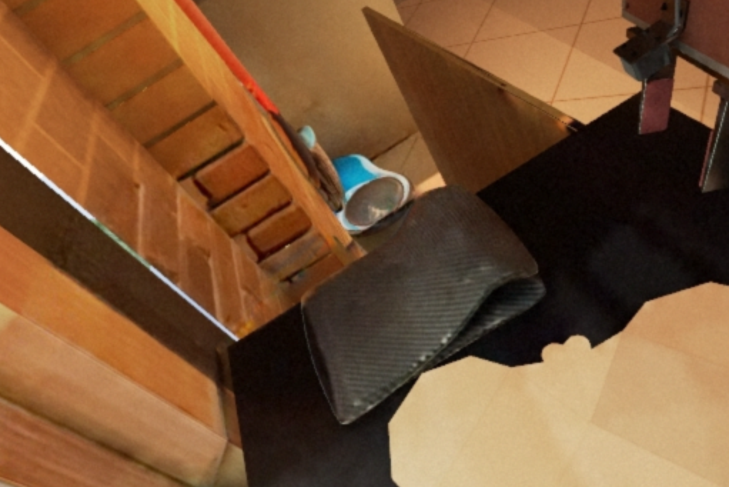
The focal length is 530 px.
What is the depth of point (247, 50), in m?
2.03
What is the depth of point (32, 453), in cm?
42.7
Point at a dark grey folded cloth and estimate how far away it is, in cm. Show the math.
Pixel: (477, 263)
Opposite edges: (311, 356), (510, 228)
Size in pixels = √((510 - 311)² + (356 - 228)²) = 237 px
True size ≈ 23.2 cm
Depth = focal length × true size / size in pixels = 530 × 23.2 / 237 = 51.9 cm
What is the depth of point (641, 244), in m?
0.47
